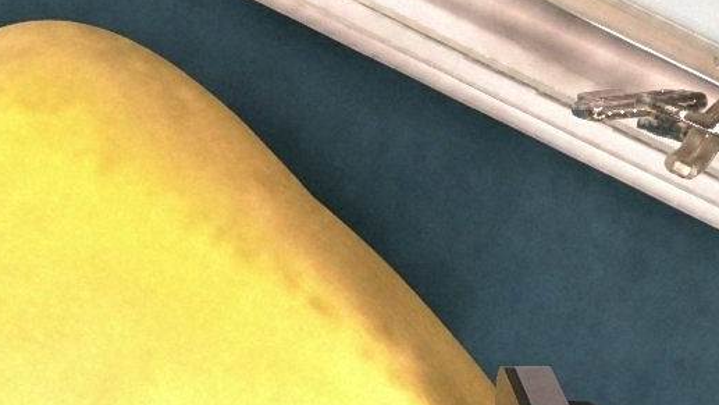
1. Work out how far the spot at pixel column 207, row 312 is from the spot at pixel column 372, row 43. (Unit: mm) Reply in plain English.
107 mm or so.
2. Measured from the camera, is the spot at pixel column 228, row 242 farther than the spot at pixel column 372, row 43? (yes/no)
No.
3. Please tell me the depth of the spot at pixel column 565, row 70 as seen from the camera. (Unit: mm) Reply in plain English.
258 mm or so.
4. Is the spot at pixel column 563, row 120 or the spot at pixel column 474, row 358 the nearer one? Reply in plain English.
That would be the spot at pixel column 563, row 120.
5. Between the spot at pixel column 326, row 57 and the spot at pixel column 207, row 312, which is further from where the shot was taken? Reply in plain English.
I think the spot at pixel column 326, row 57.
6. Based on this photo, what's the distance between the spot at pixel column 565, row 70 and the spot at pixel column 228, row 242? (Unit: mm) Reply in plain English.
The distance is about 84 mm.
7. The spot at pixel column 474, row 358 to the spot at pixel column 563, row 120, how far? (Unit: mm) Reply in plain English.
Just about 99 mm.
